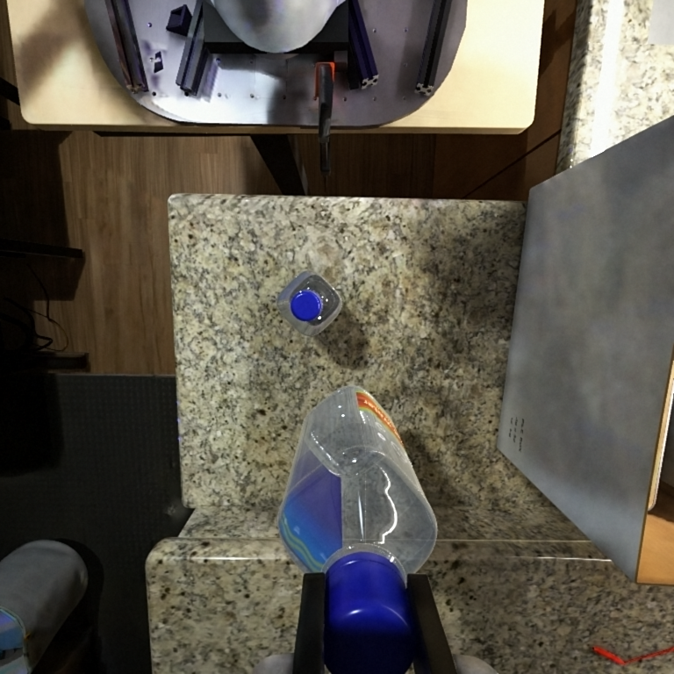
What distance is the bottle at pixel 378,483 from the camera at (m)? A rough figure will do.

Around 0.14 metres.

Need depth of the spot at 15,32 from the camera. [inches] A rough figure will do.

Maybe 17 inches.

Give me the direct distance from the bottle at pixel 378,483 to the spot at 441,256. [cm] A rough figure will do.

43 centimetres or so.

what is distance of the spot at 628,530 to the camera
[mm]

About 296 millimetres from the camera.

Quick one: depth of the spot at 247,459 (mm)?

Approximately 546 millimetres.

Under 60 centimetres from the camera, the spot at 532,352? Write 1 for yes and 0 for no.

1

